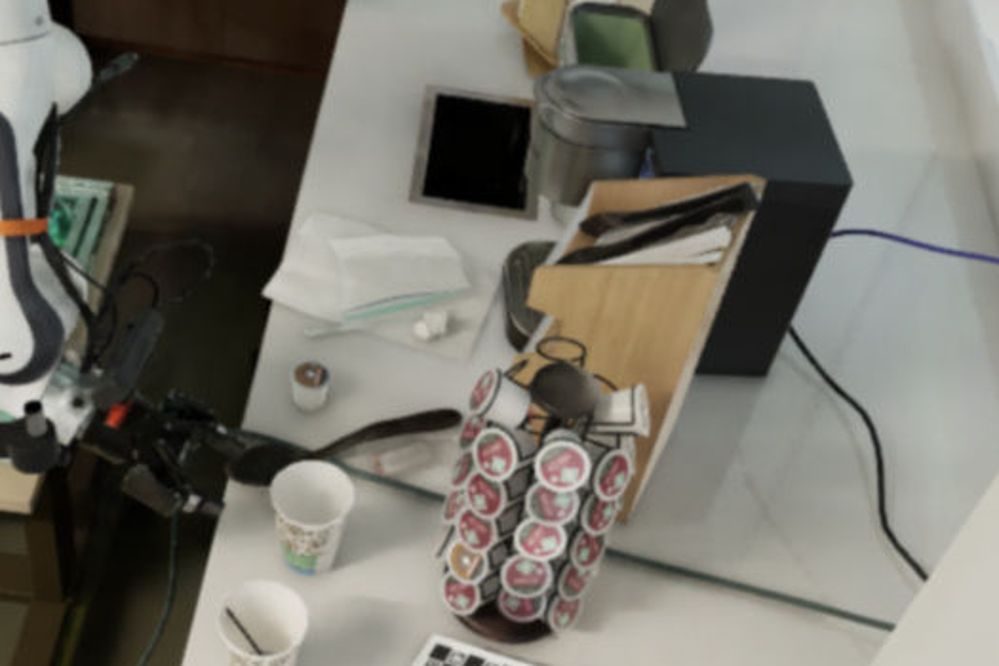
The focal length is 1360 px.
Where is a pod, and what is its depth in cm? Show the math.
Location: (491, 459)
Opposite edges: (475, 438), (514, 471)
Apparent size = √((514 − 475)² + (471 − 438)²) = 51 px
Actual size ≈ 5.0 cm
Distance = focal length × actual size ÷ apparent size = 1360 × 5.0 ÷ 51 = 133.3 cm
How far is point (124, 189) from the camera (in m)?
2.06
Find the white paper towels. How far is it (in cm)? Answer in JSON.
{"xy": [313, 293], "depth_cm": 178.2}
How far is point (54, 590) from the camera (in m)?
2.26
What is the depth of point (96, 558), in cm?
237.7
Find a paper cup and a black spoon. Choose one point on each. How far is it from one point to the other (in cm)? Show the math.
Paper cup: at (303, 512), depth ≈ 150.1 cm
Black spoon: at (254, 469), depth ≈ 156.9 cm
Offset across the image ≈ 7.7 cm
Depth offset = 156.9 − 150.1 = 6.8 cm
Distance = √(offset across the image² + depth offset²) = √(7.7² + 6.8²) = 10.3 cm
